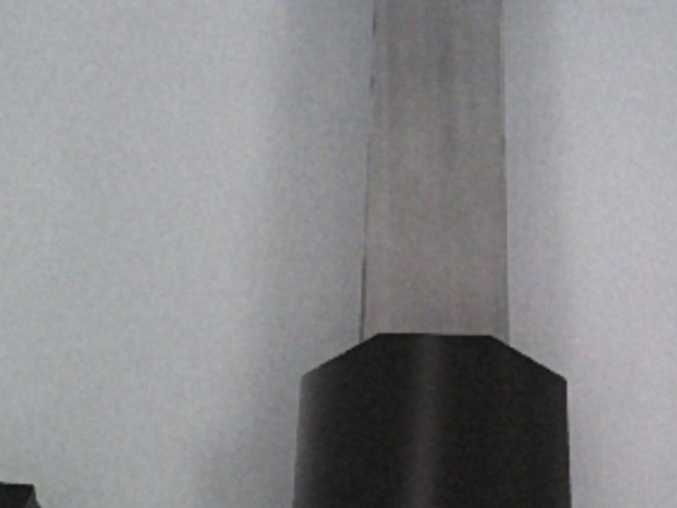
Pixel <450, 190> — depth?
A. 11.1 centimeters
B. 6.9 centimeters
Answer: A.
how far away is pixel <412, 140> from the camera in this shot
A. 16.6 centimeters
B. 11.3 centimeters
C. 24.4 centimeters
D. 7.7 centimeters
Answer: B.
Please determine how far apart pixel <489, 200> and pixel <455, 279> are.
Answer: 0.6 centimeters
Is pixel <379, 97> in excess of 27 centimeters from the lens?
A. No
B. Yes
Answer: A.
